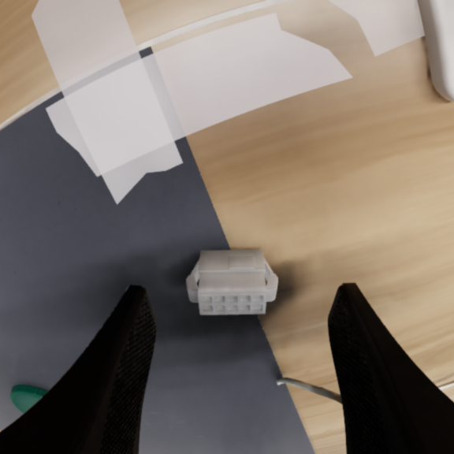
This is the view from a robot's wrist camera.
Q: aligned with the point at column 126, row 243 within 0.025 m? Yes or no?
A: No
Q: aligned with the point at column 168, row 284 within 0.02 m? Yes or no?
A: No
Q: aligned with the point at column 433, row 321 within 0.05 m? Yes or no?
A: No
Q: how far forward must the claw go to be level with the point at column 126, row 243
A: Approximately 0.023 m.
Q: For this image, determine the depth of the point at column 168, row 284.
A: 0.129 m.
